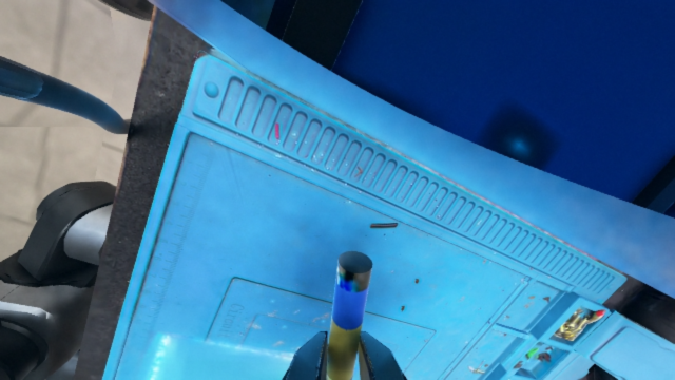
> what is distance between the surface at (21, 281) and the battery @ (344, 325)
I need it in inches. Round it. Format: JSON
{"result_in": 16}
> I want the one farther from the camera, the battery @ (344, 325) or the surface at (227, 315). Format: JSON
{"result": "surface at (227, 315)"}
> I want the one farther from the camera, the surface at (327, 131) or the surface at (21, 281). Format: JSON
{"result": "surface at (21, 281)"}
> How far is the surface at (154, 375) from me, looking through this camera? I need it in inches. Round it. Format: JSON
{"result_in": 5}
> Range to the surface at (503, 0)? I need it in inches. Round it. Format: JSON
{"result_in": 3}
> From where this photo was taken, how far away is the surface at (300, 183)? I need it in inches. Round it. Format: JSON
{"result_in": 4}
